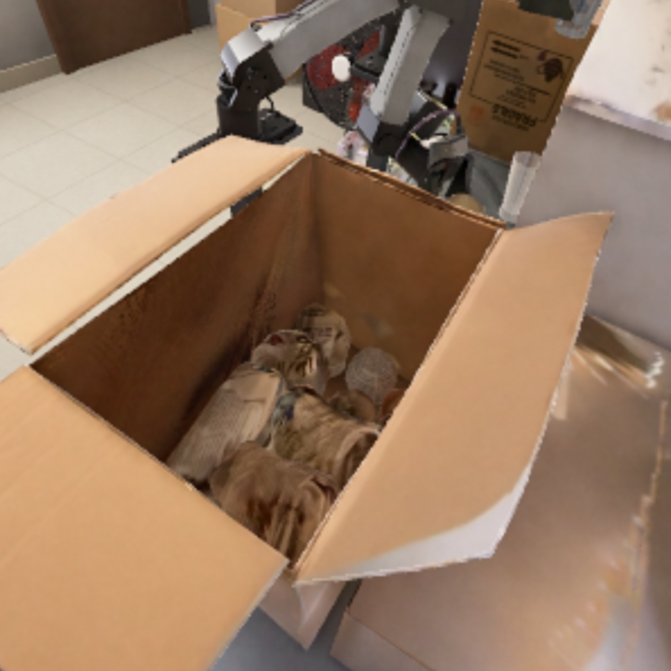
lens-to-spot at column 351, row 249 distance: 62.2 cm.
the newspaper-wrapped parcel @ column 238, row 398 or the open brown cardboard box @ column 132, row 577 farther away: The newspaper-wrapped parcel.
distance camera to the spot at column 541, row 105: 101.3 cm.
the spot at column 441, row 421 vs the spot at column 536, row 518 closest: The spot at column 441, row 421.
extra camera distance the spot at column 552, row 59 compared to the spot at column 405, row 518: 66.8 cm.
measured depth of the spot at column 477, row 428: 29.4 cm.
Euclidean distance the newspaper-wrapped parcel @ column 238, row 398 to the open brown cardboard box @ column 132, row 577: 30.8 cm.
